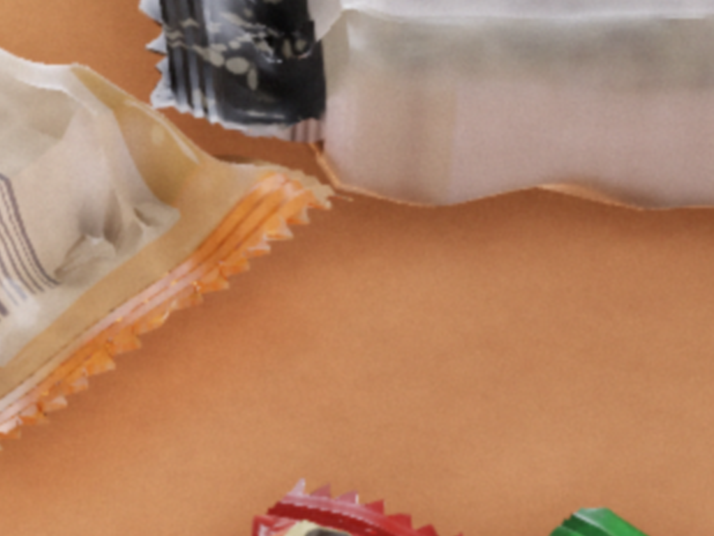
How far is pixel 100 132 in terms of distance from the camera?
0.434 metres

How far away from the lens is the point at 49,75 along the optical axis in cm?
43.6

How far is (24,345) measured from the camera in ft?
1.376

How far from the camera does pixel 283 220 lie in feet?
1.429

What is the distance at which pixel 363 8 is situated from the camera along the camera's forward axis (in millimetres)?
448

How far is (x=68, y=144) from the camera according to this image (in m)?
0.430

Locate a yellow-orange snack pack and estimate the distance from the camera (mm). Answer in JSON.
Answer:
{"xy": [47, 227], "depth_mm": 429}

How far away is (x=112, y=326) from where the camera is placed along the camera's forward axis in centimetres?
42.2

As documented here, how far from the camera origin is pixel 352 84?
1.460 ft

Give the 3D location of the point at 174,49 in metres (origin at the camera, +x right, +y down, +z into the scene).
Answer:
(-0.017, -0.021, 0.449)

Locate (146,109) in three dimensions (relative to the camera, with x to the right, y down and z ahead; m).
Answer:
(-0.019, -0.014, 0.438)
